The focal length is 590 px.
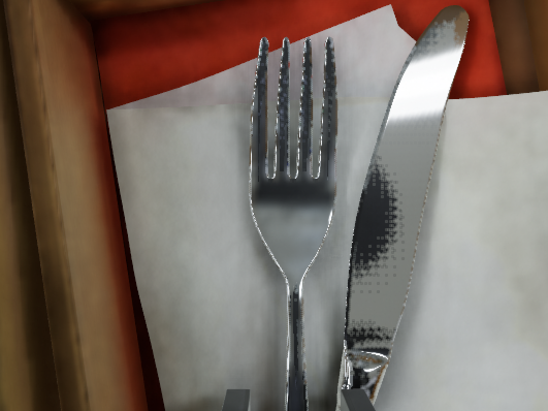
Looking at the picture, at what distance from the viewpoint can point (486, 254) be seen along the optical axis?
18.4 cm

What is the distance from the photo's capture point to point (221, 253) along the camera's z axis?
0.606ft

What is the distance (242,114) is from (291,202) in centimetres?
3.3

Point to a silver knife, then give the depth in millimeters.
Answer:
(445,41), 186 millimeters

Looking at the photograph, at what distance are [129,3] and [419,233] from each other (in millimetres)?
115

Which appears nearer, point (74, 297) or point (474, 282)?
point (74, 297)

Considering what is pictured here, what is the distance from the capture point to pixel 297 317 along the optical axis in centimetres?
17.3

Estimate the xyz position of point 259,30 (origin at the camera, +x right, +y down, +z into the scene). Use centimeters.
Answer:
(-0.5, -5.7, 19.2)

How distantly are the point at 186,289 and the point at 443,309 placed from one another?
0.080m

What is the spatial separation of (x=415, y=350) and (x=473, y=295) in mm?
25

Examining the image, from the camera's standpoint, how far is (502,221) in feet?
0.599

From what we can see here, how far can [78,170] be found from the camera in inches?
6.16

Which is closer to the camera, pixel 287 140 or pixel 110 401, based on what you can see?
pixel 110 401

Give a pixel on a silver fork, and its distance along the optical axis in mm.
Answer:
(289, 202), 183 mm

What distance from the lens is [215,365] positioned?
18.2 centimetres

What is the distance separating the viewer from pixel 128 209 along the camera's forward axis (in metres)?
0.177

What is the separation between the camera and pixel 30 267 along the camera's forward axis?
0.477ft

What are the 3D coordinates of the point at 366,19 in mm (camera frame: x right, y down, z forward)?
(29, -58, 185)

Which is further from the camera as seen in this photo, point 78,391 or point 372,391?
point 372,391
